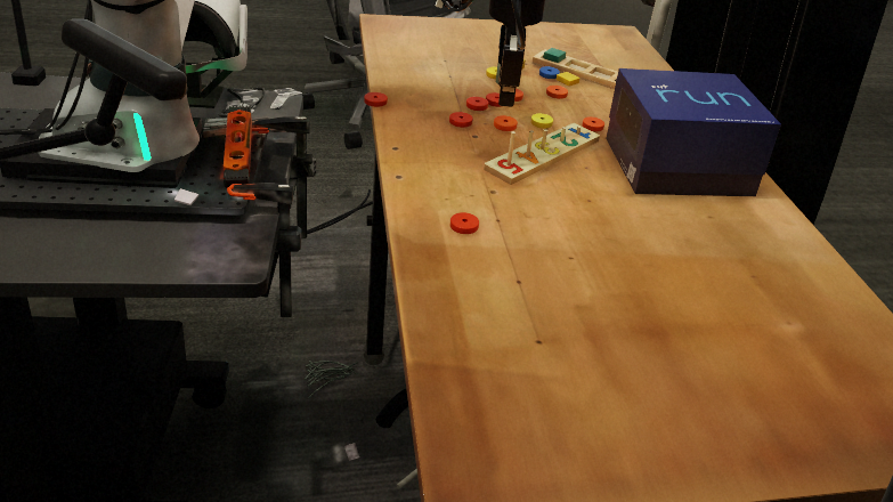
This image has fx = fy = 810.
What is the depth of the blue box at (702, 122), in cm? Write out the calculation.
Real span ≈ 25.1 cm
Edges: (610, 118), (779, 127)
Apparent span = √((779 − 610)² + (127 − 118)²) = 169 px
Distance from the camera = focal length × real span / apparent span = 810 × 25.1 / 169 = 120.3 cm
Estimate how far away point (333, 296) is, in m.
2.203
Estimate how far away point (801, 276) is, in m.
1.033
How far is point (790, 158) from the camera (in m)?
1.367
